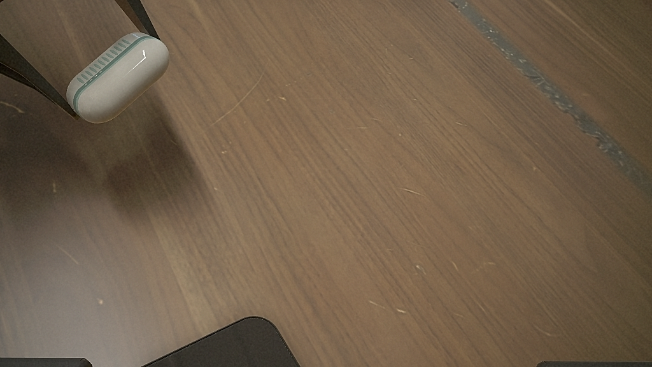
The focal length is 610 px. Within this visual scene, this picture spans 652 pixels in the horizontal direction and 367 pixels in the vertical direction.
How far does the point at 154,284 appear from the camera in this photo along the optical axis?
36.5 centimetres

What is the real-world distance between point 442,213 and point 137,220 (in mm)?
207

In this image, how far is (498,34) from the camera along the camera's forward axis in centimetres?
58.0

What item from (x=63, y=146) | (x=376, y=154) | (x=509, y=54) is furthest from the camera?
(x=509, y=54)

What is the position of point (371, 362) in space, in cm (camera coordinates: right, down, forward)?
(2.6, 10.4, 35.4)

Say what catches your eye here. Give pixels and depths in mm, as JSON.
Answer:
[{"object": "white earbud case", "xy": [134, 51], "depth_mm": 329}]

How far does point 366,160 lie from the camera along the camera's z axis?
1.486 ft

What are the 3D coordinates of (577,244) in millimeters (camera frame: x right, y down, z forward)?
(178, 43, 432)

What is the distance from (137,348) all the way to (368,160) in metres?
0.208

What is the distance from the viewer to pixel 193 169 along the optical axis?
424mm

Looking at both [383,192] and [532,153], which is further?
[532,153]

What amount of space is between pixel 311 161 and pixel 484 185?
0.130 m

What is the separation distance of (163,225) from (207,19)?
0.218 meters

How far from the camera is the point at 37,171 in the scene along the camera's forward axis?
0.404m

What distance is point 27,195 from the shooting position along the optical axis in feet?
1.283

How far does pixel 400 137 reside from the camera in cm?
47.3

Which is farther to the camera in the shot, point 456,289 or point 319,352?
point 456,289

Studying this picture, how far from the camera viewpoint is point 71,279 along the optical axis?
359 millimetres
